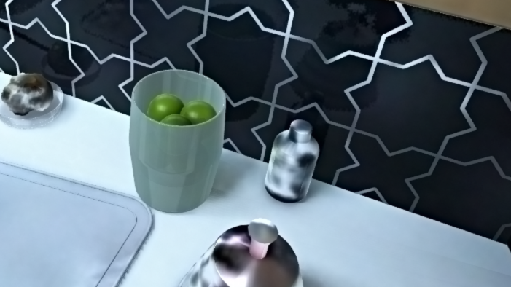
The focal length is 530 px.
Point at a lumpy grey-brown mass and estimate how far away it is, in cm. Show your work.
Position in the image: (30, 87)
Edges: (1, 99), (52, 86)
Apparent size = sqrt((52 - 1)**2 + (99 - 86)**2) = 53 px
Physical size ~ 7.6 cm
Distance from the camera = focal length * physical size / apparent size = 530 * 7.6 / 53 = 76.0 cm
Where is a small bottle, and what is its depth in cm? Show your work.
Position in the image: (289, 156)
Edges: (270, 155), (314, 166)
Apparent size = sqrt((314 - 270)**2 + (166 - 155)**2) = 45 px
Physical size ~ 5.9 cm
Distance from the camera = focal length * physical size / apparent size = 530 * 5.9 / 45 = 69.5 cm
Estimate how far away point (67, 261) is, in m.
0.619
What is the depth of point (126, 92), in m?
0.808
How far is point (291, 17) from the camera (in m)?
0.626
